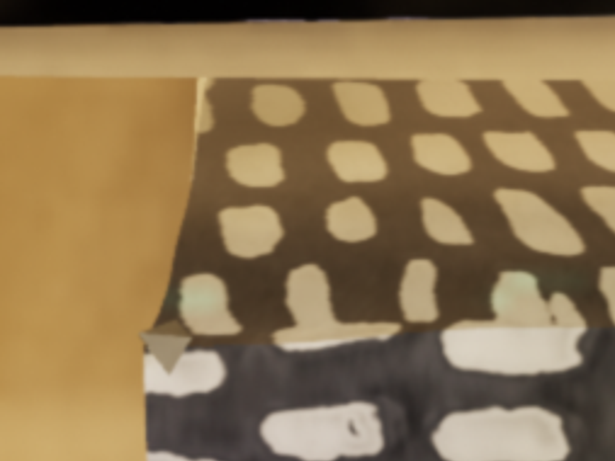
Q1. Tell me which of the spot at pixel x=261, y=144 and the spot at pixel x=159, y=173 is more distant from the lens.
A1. The spot at pixel x=159, y=173

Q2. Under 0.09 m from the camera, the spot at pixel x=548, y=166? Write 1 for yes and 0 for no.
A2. 0

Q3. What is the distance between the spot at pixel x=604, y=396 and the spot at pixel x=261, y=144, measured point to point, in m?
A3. 0.044 m

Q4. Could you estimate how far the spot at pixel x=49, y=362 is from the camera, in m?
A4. 0.283 m

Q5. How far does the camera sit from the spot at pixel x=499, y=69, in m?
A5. 0.117 m

